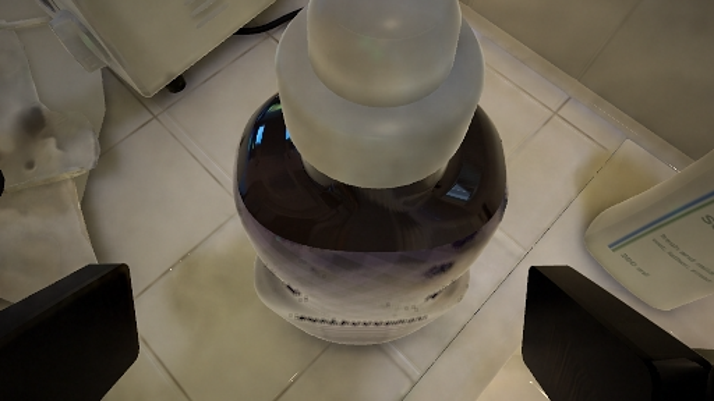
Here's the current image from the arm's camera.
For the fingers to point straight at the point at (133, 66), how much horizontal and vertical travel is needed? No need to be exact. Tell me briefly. Slide 15 cm to the left and 7 cm up.
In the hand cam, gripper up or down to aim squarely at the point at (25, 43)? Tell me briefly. Head up to aim at the point at (25, 43).
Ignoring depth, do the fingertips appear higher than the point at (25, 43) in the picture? No.
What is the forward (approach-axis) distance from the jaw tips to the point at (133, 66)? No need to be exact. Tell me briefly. About 20 cm.
